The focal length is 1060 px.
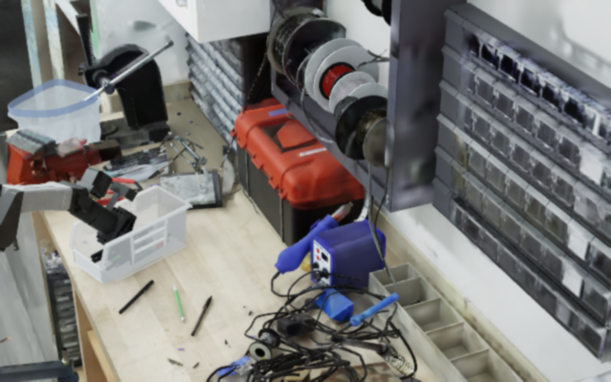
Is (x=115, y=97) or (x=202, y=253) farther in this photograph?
(x=115, y=97)

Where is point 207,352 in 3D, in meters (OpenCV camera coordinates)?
(-0.216, 0.358, 2.333)

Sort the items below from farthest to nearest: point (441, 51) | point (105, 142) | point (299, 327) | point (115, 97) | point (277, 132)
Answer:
point (115, 97) → point (105, 142) → point (277, 132) → point (299, 327) → point (441, 51)

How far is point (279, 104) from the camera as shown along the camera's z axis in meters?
2.989

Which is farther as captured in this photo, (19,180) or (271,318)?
(19,180)

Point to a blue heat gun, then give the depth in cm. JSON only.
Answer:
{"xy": [286, 260], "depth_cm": 252.5}

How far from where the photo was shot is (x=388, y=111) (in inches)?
86.71

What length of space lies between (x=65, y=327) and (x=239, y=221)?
92.3 centimetres

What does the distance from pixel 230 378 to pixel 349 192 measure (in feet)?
1.909

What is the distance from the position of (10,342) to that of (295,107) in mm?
1739

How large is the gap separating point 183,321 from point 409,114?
71.5cm

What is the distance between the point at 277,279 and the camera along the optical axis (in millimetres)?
2574

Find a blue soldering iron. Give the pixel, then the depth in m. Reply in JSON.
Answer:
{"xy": [356, 318], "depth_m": 2.363}

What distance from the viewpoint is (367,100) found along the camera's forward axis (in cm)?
226.9

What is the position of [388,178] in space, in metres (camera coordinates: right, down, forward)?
(0.178, -0.028, 2.271)

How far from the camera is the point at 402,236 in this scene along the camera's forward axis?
2604 millimetres

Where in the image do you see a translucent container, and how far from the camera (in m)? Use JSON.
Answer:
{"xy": [165, 218], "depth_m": 2.590}

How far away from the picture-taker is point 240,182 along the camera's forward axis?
9.737 ft

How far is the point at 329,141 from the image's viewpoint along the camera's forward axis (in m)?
2.509

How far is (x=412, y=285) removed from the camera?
2.465 m
